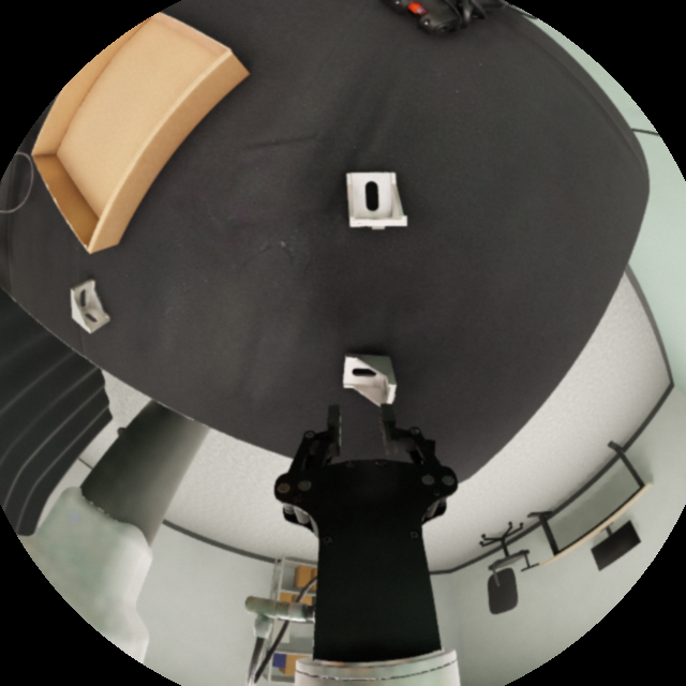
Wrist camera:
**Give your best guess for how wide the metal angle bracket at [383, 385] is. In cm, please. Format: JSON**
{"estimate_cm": 3.9}

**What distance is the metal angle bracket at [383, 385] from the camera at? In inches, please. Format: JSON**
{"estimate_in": 9.0}

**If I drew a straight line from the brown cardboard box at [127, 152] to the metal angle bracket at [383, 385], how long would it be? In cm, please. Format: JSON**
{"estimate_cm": 33.3}

